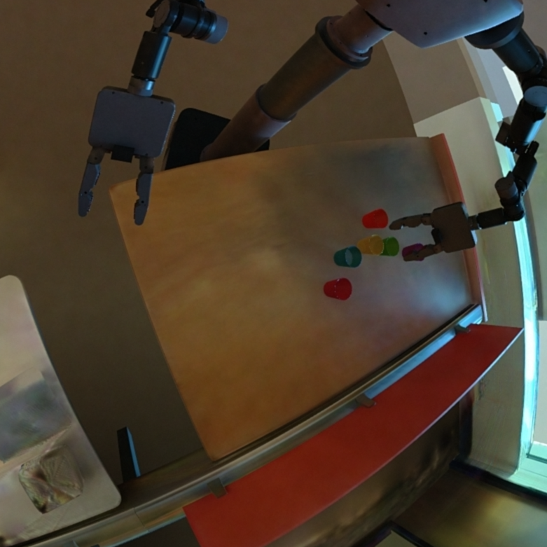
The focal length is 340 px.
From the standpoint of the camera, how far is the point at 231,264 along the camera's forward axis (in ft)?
3.50

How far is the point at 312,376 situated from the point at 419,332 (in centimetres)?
61.2

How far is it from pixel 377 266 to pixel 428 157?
710mm

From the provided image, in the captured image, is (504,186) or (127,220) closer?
(504,186)

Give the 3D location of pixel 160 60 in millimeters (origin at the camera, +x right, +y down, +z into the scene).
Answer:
(-187, -369, 491)

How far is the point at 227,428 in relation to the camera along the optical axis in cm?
102.9

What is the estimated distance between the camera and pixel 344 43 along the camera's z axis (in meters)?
0.68

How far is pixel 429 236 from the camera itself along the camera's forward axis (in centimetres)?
152.6

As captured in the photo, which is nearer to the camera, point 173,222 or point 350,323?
point 173,222

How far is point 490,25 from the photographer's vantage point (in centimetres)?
46.7

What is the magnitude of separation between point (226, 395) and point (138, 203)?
660 millimetres

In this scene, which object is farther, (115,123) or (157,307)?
(157,307)

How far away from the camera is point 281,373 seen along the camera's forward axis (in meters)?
1.13

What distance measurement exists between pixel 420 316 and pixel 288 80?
1139 millimetres

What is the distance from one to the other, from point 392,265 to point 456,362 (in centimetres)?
48.8

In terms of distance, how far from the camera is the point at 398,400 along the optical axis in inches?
44.63

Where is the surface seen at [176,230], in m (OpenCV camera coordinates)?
(-0.288, -0.132, 0.993)

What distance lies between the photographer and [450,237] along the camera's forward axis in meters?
0.98

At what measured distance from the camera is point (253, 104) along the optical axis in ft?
3.37

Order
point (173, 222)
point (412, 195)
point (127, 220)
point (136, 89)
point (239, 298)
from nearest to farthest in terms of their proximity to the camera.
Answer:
point (136, 89), point (127, 220), point (173, 222), point (239, 298), point (412, 195)

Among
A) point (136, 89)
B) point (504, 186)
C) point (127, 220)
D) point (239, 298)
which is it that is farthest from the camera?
point (239, 298)

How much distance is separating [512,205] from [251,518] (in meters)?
1.11

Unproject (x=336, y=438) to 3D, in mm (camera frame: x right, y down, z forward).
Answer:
(213, 541, 1031)
